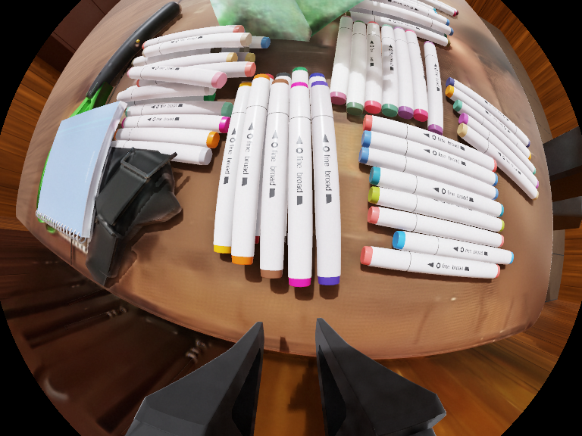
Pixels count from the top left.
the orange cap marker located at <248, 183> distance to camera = 133 mm.
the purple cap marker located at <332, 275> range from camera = 123 mm.
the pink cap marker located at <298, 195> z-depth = 129 mm.
